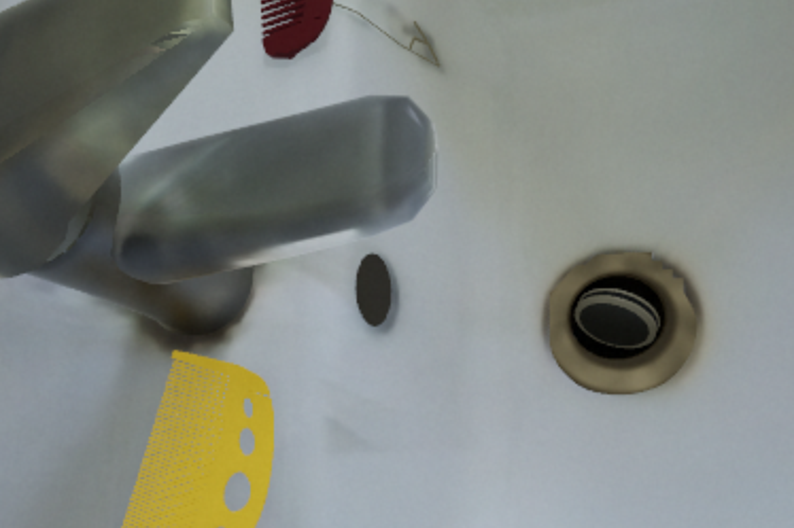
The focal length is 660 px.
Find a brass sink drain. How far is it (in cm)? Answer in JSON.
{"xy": [650, 365], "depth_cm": 30.7}
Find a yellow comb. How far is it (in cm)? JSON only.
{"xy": [223, 459], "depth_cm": 24.2}
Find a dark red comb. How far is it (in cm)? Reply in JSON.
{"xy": [298, 32], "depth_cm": 25.9}
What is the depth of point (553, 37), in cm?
33.2
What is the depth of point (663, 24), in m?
0.31
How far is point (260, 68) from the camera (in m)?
0.27
